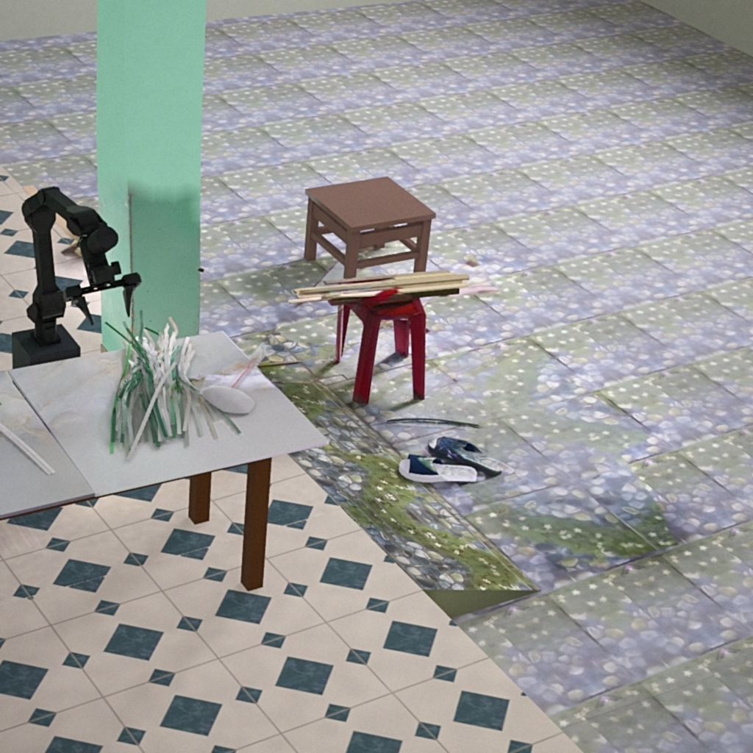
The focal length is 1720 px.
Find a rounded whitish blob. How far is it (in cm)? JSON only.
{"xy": [223, 394], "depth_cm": 433.2}
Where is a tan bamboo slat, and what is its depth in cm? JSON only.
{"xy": [347, 288], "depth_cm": 556.4}
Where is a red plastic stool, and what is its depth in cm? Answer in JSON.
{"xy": [407, 323], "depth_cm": 584.0}
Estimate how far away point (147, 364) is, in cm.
444.3
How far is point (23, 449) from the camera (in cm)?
408.6
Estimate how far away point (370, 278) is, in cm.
566.7
